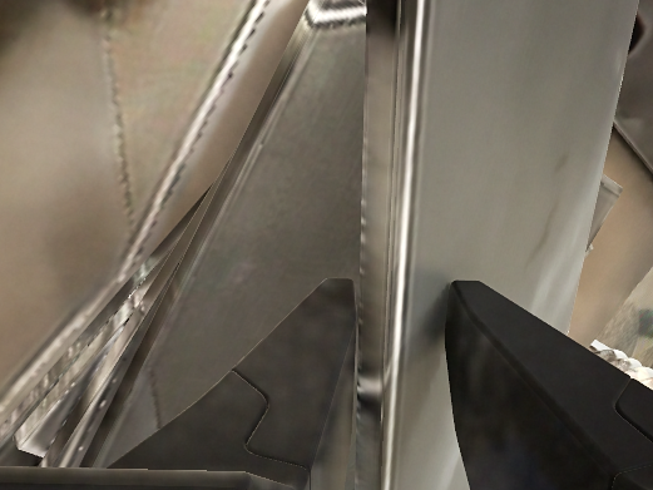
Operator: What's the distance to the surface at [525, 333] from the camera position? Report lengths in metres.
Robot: 0.086 metres
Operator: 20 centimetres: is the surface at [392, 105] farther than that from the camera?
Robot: no
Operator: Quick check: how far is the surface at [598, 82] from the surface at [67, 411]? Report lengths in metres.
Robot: 0.125 metres
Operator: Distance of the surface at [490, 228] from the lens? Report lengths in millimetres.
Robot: 118 millimetres
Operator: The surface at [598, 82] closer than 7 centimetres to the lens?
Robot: no
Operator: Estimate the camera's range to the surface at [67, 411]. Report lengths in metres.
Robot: 0.143 metres
